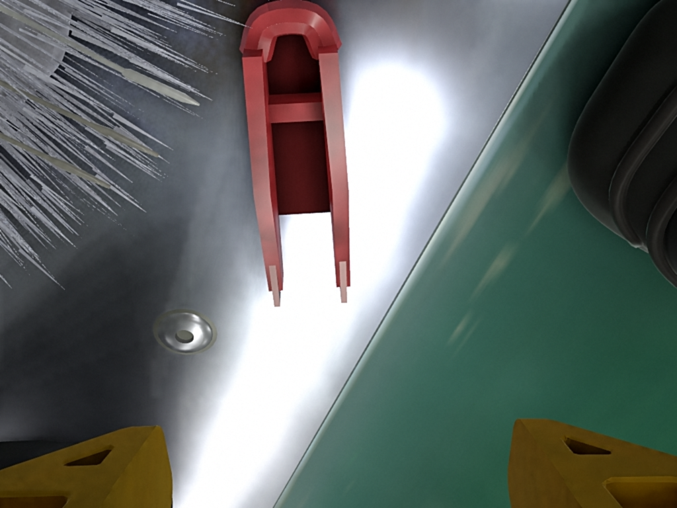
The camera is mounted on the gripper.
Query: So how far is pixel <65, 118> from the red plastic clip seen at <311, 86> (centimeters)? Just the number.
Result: 5
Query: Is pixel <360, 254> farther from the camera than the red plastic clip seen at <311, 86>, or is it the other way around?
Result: pixel <360, 254>
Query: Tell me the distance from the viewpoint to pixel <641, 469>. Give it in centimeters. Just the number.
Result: 7
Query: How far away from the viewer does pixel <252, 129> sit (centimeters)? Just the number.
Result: 13
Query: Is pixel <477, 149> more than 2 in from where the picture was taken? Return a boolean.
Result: true
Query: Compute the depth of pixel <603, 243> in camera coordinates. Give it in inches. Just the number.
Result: 8
